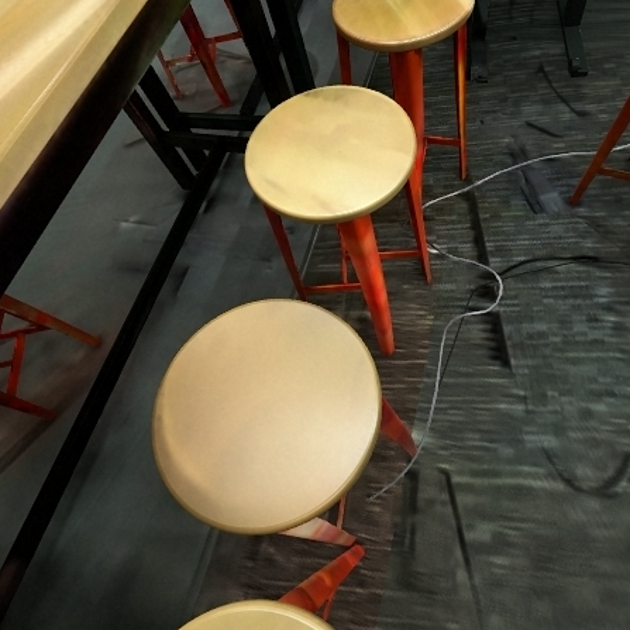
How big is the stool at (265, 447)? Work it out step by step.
Physical span ≈ 32.5 cm
Opposite edges: (210, 526), (350, 326)
Apparent span = √((350 − 210)² + (526 − 326)²) = 244 px
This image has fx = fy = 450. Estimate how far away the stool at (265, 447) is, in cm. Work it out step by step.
Distance from the camera = focal length × physical span ÷ apparent span = 450 × 32.5 ÷ 244 = 59.9 cm
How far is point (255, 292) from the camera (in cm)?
150.7
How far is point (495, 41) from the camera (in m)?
1.909
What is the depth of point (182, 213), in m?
1.305
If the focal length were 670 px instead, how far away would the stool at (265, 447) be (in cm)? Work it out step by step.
Distance from the camera = focal length × physical span ÷ apparent span = 670 × 32.5 ÷ 244 = 89.2 cm
